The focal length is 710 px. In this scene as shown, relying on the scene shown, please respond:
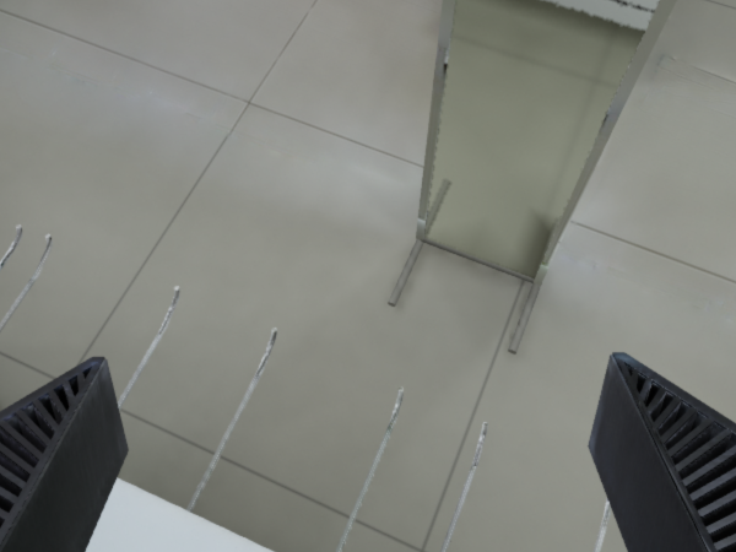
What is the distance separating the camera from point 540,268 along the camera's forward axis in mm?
1512

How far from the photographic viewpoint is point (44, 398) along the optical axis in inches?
5.38

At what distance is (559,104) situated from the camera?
1.081m

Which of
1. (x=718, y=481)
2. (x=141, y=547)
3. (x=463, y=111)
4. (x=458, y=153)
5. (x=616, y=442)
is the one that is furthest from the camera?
(x=458, y=153)

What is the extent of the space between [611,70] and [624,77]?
0.022 m

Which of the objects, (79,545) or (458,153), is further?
(458,153)

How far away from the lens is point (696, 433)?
125 mm

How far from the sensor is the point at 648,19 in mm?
888

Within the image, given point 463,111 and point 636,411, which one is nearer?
point 636,411

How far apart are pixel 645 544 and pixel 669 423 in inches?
0.88

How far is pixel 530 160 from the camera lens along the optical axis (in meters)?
1.224

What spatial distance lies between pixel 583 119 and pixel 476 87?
17.4 centimetres

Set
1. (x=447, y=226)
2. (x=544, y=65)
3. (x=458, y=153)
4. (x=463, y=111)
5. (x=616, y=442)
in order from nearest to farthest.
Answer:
1. (x=616, y=442)
2. (x=544, y=65)
3. (x=463, y=111)
4. (x=458, y=153)
5. (x=447, y=226)

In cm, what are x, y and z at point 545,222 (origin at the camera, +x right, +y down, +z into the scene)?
(34.5, -10.4, 136.9)

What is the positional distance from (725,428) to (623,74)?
3.125 feet

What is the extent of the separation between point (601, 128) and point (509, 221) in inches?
14.44

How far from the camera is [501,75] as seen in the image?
1079 mm

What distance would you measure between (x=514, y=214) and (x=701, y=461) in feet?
4.250

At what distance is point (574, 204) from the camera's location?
4.164 feet

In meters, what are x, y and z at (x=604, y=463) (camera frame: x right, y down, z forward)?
(0.050, 0.039, 0.147)

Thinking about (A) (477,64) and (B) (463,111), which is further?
(B) (463,111)

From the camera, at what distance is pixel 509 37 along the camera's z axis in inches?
39.66

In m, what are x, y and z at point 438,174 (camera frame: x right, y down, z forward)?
(0.138, -0.198, 1.379)
